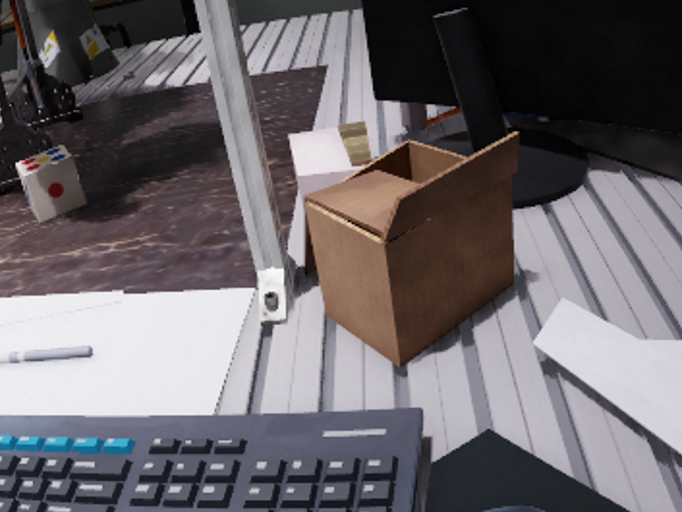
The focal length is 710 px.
Operator: Distance of the surface at (342,427) from camera < 83cm? Return a boolean.
Robot: True
Operator: What's the depth of the surface at (284,304) in this frame? Answer in a sentence.
Robot: The distance from the camera to the surface at (284,304) is 47.9cm.
Operator: Tell me the distance from the viewpoint to the surface at (460,95). Answer in a sentence.
Robot: The surface at (460,95) appears at a camera distance of 61.7cm.
Operator: What's the depth to the surface at (362,113)? Answer in a sentence.
Robot: The range from the camera to the surface at (362,113) is 82.6cm.
Operator: Need depth of the surface at (97,464) from the camera. Answer in a sentence.
Robot: The camera sees the surface at (97,464) at a depth of 34.9cm.
Operator: How far away does the surface at (109,236) sit from the point where this was shot? Answer in a sentence.
Robot: The surface at (109,236) is at a depth of 63.7cm.
Operator: Looking at this photo, what's the depth of the surface at (12,180)? Answer in a sentence.
Robot: The surface at (12,180) appears at a camera distance of 77.4cm.
